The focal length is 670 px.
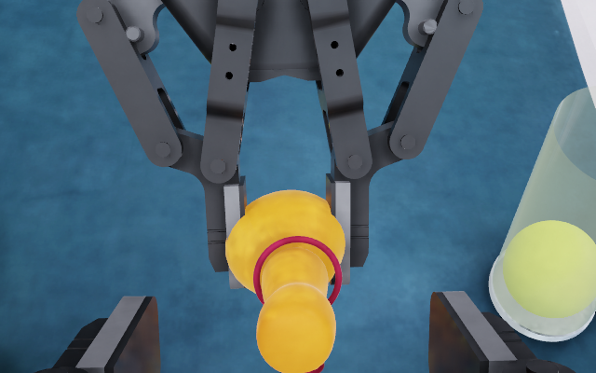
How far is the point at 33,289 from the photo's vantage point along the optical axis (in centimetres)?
46.9

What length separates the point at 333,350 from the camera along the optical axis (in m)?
0.448

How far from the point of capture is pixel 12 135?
547 mm

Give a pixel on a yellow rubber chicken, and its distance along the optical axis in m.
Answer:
(262, 246), 0.213 m

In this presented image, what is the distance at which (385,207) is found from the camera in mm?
513

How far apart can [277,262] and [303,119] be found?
0.367m

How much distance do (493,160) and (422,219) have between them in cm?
8.5

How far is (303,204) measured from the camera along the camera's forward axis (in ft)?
0.738

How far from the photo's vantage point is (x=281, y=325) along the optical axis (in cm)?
16.6

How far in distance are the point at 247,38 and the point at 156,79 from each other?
0.040 meters

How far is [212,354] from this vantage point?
444 mm

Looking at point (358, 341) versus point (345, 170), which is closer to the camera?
point (345, 170)

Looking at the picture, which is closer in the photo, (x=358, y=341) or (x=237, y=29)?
(x=237, y=29)

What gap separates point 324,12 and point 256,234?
0.074 m

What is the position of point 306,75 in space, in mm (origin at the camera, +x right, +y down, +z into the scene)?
(3, -37, 221)

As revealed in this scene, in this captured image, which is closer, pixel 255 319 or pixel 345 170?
pixel 345 170

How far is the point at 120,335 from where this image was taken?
127 mm

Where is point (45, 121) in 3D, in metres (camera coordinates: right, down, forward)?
(-0.211, -0.054, 0.556)
